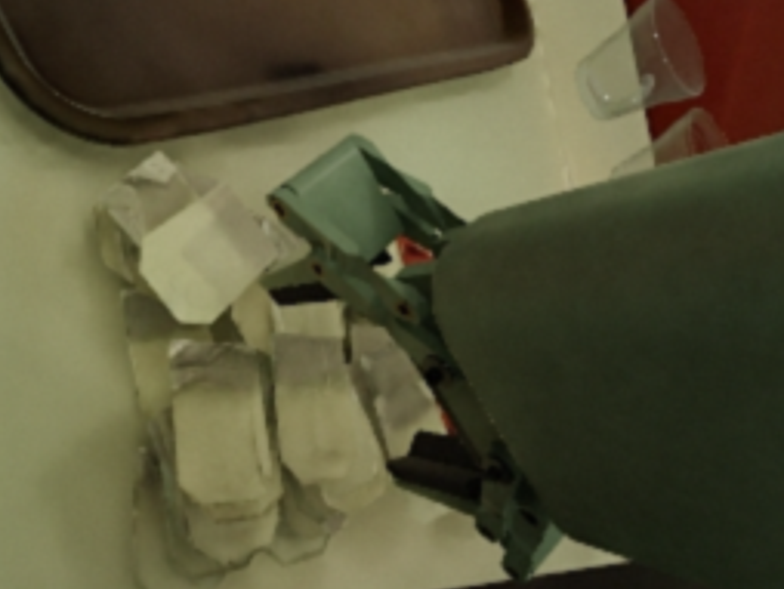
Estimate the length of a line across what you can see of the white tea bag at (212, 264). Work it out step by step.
Physical span ≈ 3.9 cm
Edge pixels: (174, 215), (237, 296)
Apparent span = √((237 − 174)² + (296 − 215)²) = 103 px
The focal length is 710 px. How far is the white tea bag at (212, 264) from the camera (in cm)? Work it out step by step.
Depth = focal length × physical span ÷ apparent span = 710 × 3.9 ÷ 103 = 26.9 cm
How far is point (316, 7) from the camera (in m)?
0.40
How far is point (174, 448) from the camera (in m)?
0.26
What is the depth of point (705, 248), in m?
0.10
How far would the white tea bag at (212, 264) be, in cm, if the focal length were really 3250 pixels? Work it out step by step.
Depth = focal length × physical span ÷ apparent span = 3250 × 3.9 ÷ 103 = 123.1 cm
